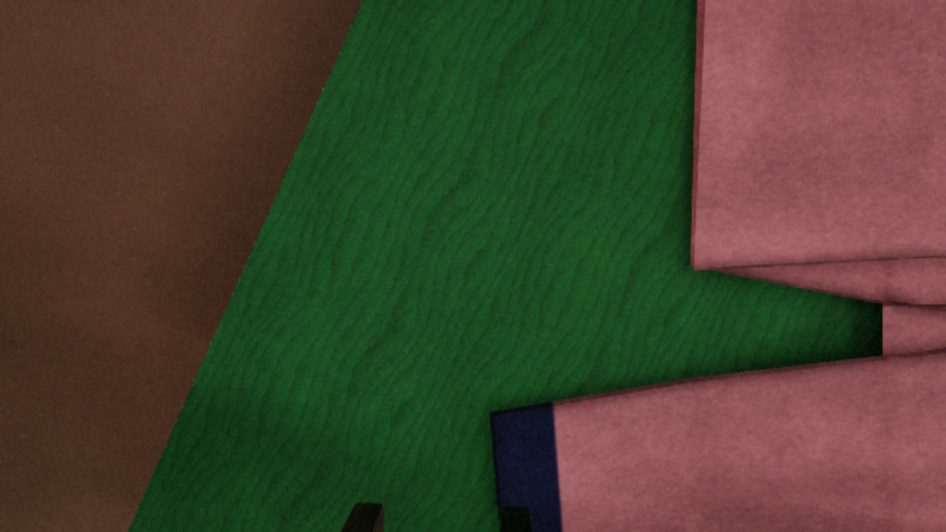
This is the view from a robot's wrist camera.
The horizontal offset in the image from the tool tip to point column 368, row 481 is 3.6 centimeters left.
The left/right displacement of point column 877, row 95 relative to the tool tip is 15.7 centimeters right.
Distance from the fingertips to point column 454, row 120: 14.9 centimeters.
